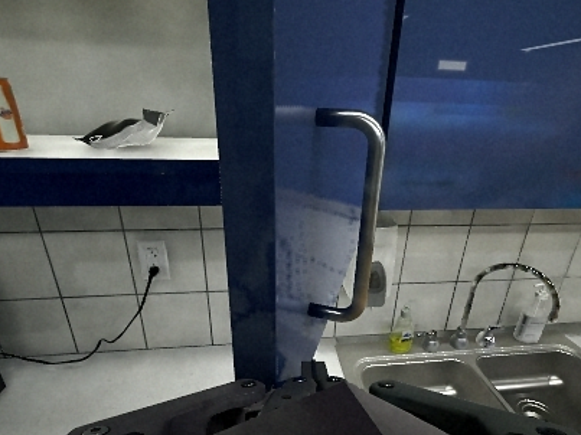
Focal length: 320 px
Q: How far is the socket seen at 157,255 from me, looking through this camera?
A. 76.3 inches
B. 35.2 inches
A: B. 35.2 inches
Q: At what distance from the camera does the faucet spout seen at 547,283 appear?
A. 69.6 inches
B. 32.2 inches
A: B. 32.2 inches
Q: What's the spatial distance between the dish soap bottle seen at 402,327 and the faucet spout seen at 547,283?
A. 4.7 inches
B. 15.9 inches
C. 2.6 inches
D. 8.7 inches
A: B. 15.9 inches
